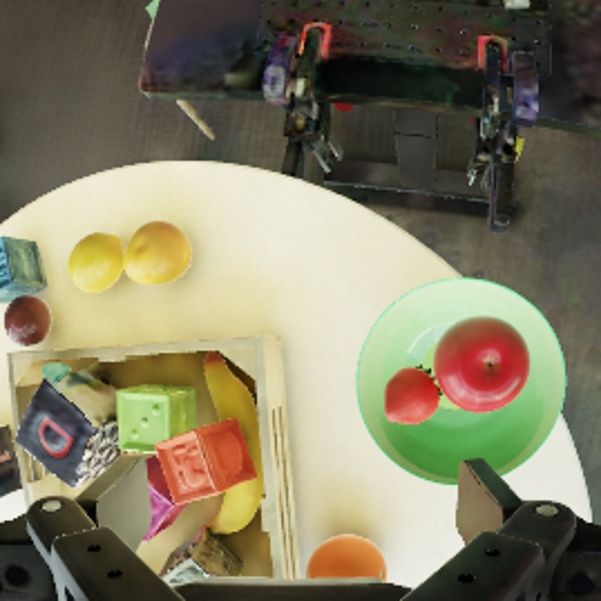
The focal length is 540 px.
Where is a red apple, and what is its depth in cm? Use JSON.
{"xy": [488, 380], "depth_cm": 37.3}
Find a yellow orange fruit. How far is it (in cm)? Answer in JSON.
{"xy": [150, 249], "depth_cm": 45.1}
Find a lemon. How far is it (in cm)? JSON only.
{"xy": [99, 271], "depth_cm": 47.2}
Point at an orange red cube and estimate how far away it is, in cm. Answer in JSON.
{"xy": [215, 472], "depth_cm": 40.7}
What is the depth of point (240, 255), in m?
0.491
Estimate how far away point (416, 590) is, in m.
0.067
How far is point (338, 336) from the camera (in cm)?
47.4
